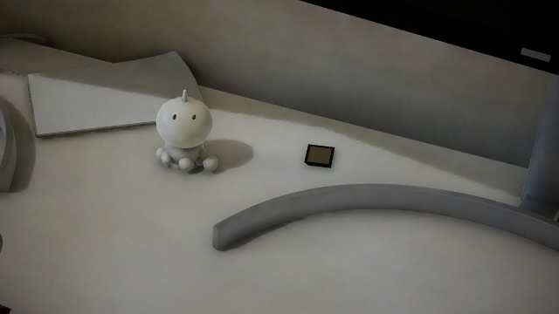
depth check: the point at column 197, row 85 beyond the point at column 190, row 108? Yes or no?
Yes
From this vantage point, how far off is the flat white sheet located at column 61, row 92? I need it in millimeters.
About 857 mm
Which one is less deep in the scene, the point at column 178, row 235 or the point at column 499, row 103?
The point at column 178, row 235
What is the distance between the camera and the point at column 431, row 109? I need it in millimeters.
About 834 mm
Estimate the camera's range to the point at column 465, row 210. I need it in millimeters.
About 730 mm
